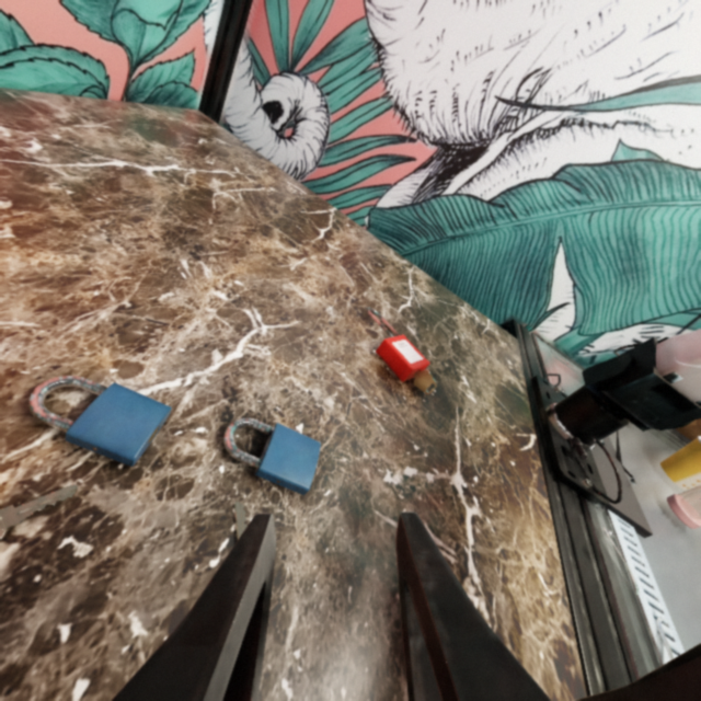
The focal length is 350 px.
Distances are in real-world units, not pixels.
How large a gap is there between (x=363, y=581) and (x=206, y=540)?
0.310ft

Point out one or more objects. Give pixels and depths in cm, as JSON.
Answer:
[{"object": "blue padlock", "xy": [295, 460], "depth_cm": 22.4}, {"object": "key", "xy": [8, 515], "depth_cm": 15.0}]

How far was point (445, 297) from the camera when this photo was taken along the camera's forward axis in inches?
24.08

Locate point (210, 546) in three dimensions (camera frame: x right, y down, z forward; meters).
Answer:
(-0.072, 0.101, 0.183)

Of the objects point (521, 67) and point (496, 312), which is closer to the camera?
point (521, 67)

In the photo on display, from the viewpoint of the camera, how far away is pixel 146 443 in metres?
0.188

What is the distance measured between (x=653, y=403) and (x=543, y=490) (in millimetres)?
144

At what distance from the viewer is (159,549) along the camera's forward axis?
171 millimetres

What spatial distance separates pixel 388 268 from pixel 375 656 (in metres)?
0.482

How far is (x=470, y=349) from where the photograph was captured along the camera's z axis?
1.691ft

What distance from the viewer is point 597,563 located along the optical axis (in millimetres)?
334

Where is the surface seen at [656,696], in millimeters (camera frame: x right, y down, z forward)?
(123, 139, 142)

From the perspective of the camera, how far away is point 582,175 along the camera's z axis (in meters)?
0.581

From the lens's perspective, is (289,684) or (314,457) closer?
(289,684)

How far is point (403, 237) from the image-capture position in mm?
714

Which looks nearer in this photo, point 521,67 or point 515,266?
point 521,67

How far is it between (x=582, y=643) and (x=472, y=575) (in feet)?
0.327

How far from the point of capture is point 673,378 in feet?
1.129
